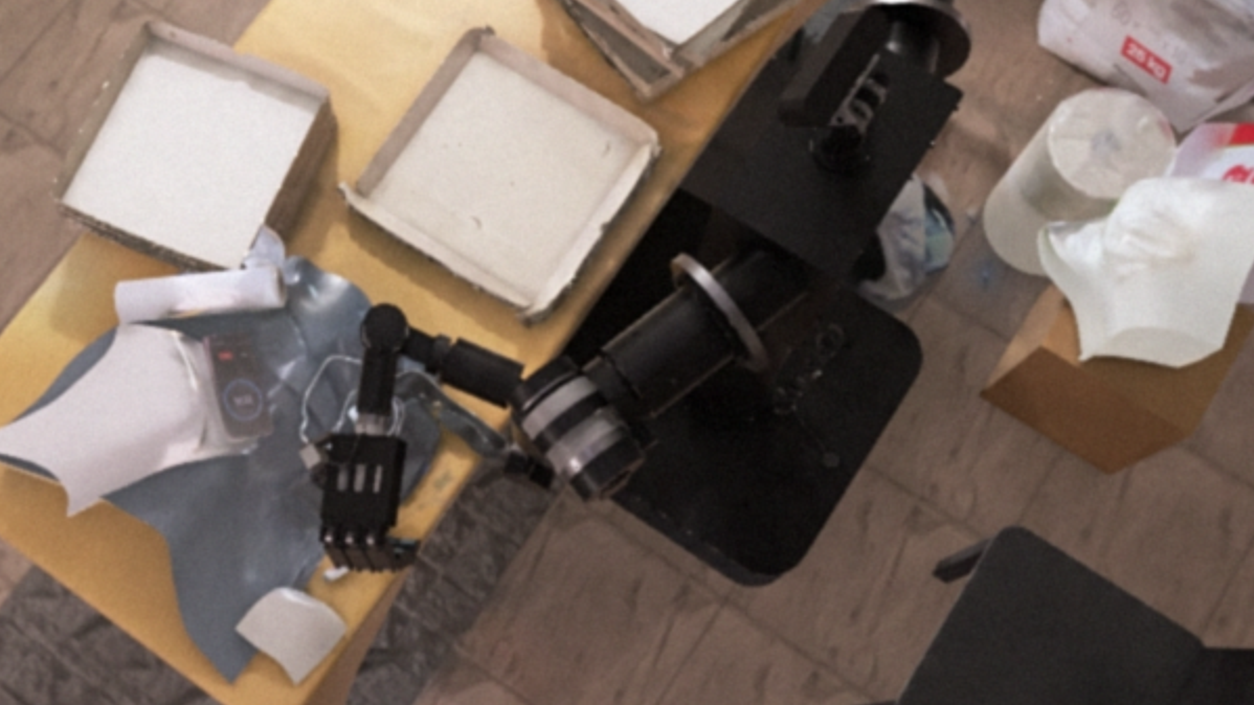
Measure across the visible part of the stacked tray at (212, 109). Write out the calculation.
Physical size ≈ 35.7 cm
Edge pixels: (96, 98), (286, 189)
Size in the image = √((286 − 96)² + (189 − 98)²) = 211 px
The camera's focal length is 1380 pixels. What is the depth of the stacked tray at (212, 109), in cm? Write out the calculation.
Distance = focal length × physical size / size in the image = 1380 × 35.7 / 211 = 233.5 cm
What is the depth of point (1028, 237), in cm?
291.2
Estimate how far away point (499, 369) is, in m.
1.957
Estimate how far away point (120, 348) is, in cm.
209.6
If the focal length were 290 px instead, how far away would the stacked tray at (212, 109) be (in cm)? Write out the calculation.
Distance = focal length × physical size / size in the image = 290 × 35.7 / 211 = 49.1 cm
